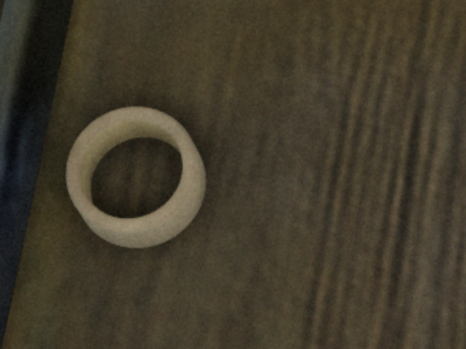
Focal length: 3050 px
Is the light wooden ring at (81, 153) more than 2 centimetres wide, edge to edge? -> yes
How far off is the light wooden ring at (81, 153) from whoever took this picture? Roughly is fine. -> 92 centimetres
